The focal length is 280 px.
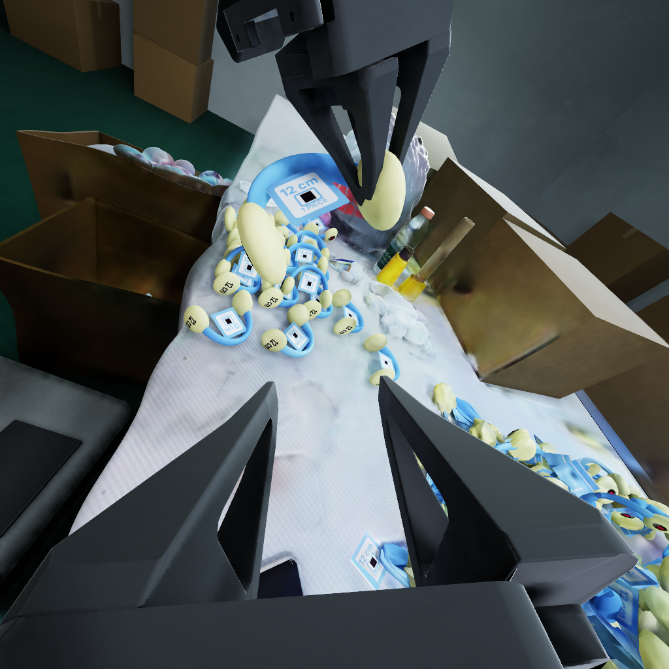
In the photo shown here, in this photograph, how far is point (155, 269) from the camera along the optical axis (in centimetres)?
102.6

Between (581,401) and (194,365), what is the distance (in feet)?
4.062

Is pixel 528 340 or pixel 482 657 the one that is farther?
pixel 528 340

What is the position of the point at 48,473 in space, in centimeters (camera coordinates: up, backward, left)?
(-31.1, -61.6, 64.0)

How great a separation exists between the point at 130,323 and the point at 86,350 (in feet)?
0.776

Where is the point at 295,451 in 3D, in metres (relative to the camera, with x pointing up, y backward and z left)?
(-0.165, -0.390, 0.055)

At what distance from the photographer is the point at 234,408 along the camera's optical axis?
0.387m

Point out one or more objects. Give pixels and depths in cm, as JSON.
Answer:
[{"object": "headphones", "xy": [349, 320], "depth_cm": 55.1}, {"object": "blue curved band", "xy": [311, 188], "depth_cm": 18.8}, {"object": "white crumpled scraps", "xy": [401, 318], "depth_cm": 68.6}, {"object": "brown cardboard box", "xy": [551, 311], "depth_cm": 62.4}]

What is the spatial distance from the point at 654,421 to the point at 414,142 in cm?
112.7

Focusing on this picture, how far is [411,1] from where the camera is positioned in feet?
0.371

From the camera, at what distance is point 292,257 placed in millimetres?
656

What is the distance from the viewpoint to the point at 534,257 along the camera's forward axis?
2.231 feet

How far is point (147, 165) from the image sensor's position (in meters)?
0.876

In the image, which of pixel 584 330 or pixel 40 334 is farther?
pixel 40 334

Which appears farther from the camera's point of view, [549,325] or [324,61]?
[549,325]

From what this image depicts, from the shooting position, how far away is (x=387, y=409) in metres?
0.102

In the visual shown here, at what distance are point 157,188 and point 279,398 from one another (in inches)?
35.86

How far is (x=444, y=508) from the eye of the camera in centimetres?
42.2
